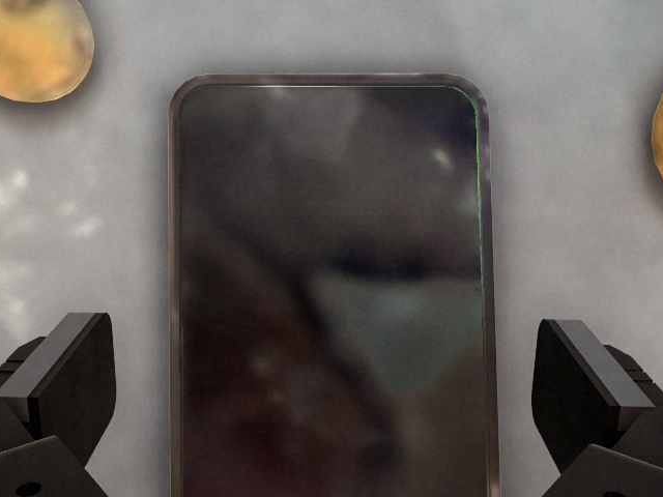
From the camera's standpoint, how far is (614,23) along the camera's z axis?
0.183 meters

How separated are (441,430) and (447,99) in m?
0.075

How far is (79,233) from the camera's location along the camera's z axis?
7.17 inches

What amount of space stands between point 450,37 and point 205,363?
0.097m

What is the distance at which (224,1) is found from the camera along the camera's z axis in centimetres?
18.3

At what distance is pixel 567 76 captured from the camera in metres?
0.183

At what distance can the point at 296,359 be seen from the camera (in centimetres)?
17.2

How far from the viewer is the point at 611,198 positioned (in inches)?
7.20

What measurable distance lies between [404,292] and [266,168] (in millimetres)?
42

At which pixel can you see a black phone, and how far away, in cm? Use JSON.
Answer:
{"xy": [275, 245], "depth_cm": 17.2}

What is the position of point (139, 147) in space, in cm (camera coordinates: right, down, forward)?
(-4.7, -2.4, 18.2)

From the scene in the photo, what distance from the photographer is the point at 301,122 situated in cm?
17.2

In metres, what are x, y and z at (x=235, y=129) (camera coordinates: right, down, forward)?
(-0.022, -0.027, 0.172)

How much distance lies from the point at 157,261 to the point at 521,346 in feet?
0.296

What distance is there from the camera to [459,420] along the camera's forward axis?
172 mm
